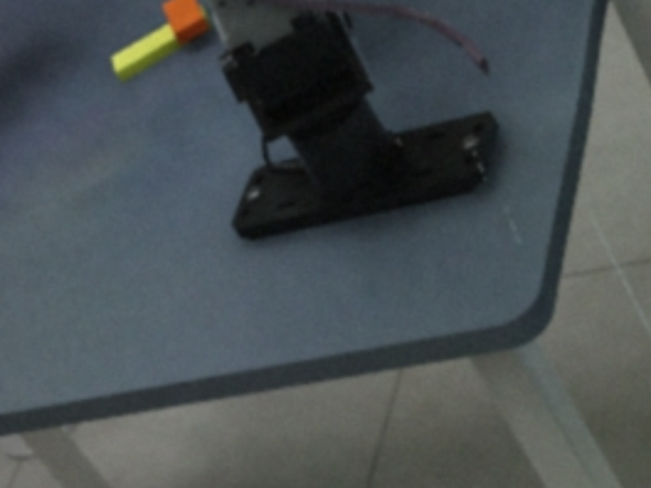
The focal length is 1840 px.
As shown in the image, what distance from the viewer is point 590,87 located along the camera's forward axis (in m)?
1.305

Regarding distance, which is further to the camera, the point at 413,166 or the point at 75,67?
the point at 75,67

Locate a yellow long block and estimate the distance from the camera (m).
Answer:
[149, 55], 1.613 m

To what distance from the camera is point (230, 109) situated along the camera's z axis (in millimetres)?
1493

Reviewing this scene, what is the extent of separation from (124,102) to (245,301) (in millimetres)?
369

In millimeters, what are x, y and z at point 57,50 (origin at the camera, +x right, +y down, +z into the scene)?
(-252, -182, 1733)

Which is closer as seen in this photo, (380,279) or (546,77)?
(380,279)

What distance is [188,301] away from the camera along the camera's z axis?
1315mm

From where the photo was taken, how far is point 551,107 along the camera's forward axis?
128.3cm

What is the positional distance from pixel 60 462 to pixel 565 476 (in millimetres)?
1098

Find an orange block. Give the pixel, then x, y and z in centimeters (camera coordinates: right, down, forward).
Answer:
[181, 20], at (-12.5, -19.3, 159.9)

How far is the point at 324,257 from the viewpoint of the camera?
1277 millimetres

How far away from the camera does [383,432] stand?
7.490 ft

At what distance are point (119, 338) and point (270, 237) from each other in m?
0.131

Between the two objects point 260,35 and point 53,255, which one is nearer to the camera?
point 260,35

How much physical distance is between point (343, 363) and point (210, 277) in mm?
170

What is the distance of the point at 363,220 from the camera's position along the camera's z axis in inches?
50.70

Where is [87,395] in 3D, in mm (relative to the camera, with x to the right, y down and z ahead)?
(-167, 106, 1288)

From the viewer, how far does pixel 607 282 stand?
229.6 centimetres
